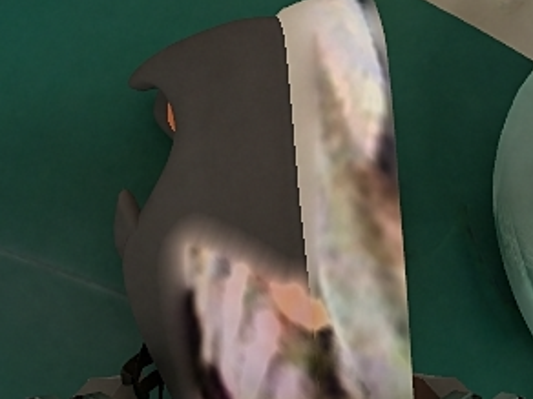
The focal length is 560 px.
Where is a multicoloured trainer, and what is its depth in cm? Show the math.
Location: (296, 226)
Endpoints: (113, 222), (399, 206)
Size in the image = sqrt((399 - 113)**2 + (222 - 206)**2) = 286 px
Actual size ~ 10.1 cm
Distance from the camera = focal length * actual size / size in the image = 560 * 10.1 / 286 = 19.8 cm
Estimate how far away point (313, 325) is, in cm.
17.7
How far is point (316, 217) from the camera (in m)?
0.186
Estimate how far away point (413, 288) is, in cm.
30.8
